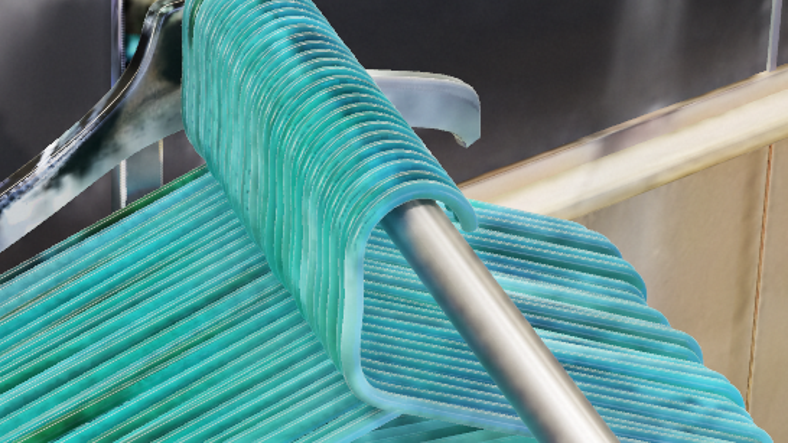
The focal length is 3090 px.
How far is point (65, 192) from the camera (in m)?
1.657
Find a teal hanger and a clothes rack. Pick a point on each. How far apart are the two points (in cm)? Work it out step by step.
Teal hanger: at (352, 254), depth ≈ 132.7 cm
Clothes rack: at (518, 349), depth ≈ 122.1 cm
Difference in the image plane ≈ 6.8 cm
Depth difference = 132.7 − 122.1 = 10.6 cm
Distance = √(difference in the image plane² + depth difference²) = √(6.8² + 10.6²) = 12.6 cm
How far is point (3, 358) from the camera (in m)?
1.504
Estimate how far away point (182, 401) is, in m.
1.435
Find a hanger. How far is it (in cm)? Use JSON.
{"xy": [158, 81], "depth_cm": 166.7}
